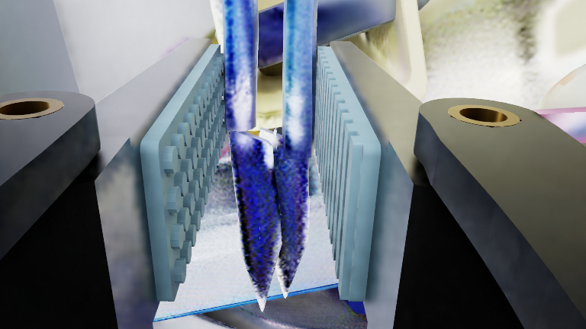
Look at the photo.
Operator: How far apart are the jaw tips and the spot at pixel (323, 31)?
Robot: around 11.4 cm
Operator: In the wrist view, how should the gripper be shifted to sit in line with the spot at pixel (394, 5)?
Robot: right: 5.2 cm and up: 0.7 cm
Operator: Find the distance between the spot at pixel (273, 95) and the camera.
Robot: around 25.1 cm
Operator: From the camera, how far is the spot at pixel (394, 5)?
Robot: around 21.2 cm
